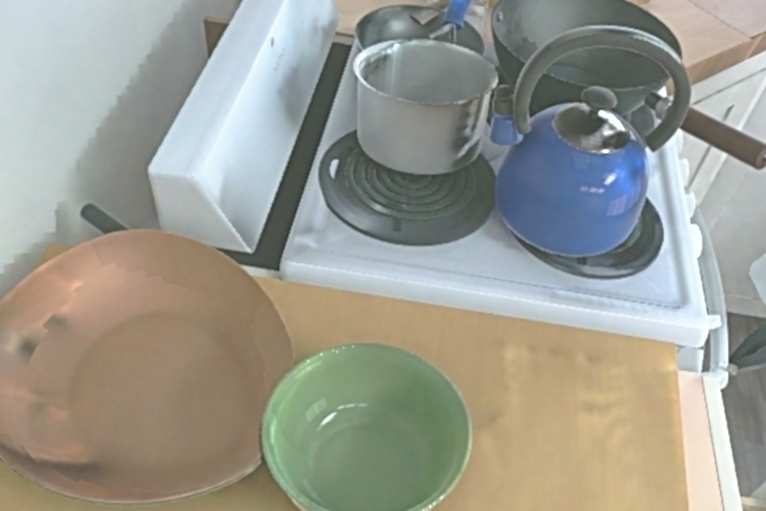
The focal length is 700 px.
The green bowl width? Round it.
0.16 metres
Give me the depth of the green bowl. Round it.
0.62 metres
How far back from the lens is the blue kettle? Round it.
0.68 metres
Which is nearest the camera out of the copper coloured dish at [113, 330] and the steel saucepan?
the copper coloured dish
